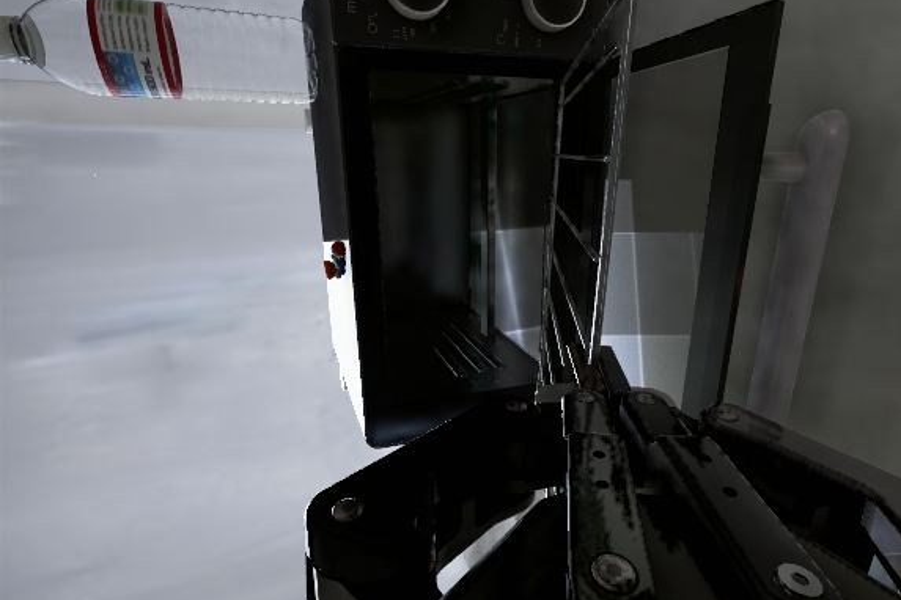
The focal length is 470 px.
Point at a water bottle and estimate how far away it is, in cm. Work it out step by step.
Location: (246, 55)
Edges: (160, 98), (167, 5)
Span in pixels = sqrt((167 - 160)^2 + (98 - 5)^2) = 93 px
Real span ≈ 6.3 cm
Depth = focal length * real span / span in pixels = 470 * 6.3 / 93 = 31.8 cm
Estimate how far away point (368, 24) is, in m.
0.285
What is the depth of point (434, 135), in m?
0.516
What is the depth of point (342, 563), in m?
0.076
